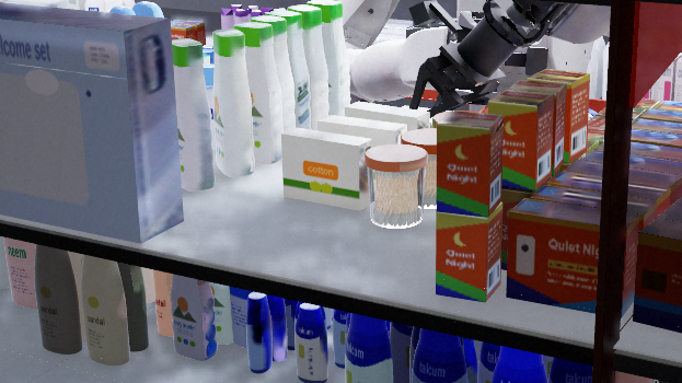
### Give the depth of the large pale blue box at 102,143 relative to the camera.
About 4.2 ft

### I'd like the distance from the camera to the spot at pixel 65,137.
About 4.3 ft

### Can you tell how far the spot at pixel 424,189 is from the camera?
About 4.4 ft

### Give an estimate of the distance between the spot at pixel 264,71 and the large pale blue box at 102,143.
About 1.0 ft

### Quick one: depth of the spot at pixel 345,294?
About 3.9 ft

